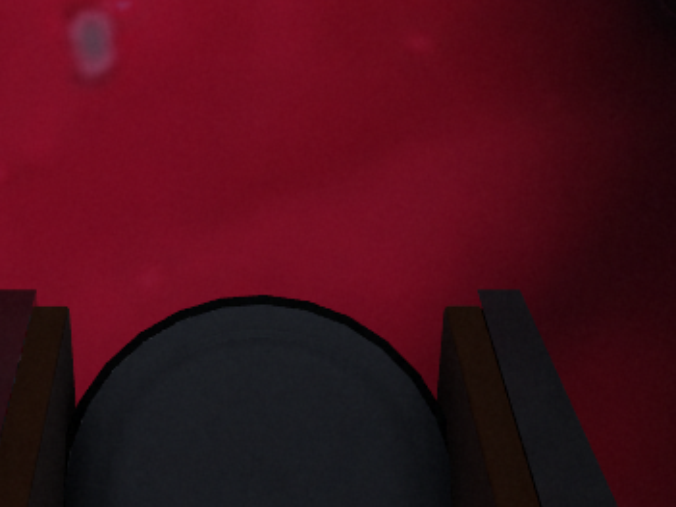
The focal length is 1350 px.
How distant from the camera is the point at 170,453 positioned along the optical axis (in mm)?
114

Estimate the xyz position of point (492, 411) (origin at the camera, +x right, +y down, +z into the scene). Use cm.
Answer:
(1.2, 1.2, 10.5)

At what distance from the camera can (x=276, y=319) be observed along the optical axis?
0.387 ft

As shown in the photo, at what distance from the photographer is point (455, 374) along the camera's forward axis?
0.113m

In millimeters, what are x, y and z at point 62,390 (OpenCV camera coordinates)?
(-23, 11, 112)

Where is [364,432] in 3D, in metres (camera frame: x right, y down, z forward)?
(0.002, 0.015, 0.116)

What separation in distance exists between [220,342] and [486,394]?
0.024 metres

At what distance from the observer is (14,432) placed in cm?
10.0

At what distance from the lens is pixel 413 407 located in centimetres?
11.7

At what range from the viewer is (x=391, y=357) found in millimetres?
119

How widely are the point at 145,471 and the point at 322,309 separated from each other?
21 mm

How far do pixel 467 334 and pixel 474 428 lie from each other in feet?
0.040

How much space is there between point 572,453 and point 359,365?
24mm

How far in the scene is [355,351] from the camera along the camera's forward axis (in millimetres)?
118

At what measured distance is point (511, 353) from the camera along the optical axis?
11.1 centimetres

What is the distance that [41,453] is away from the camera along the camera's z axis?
0.100 meters
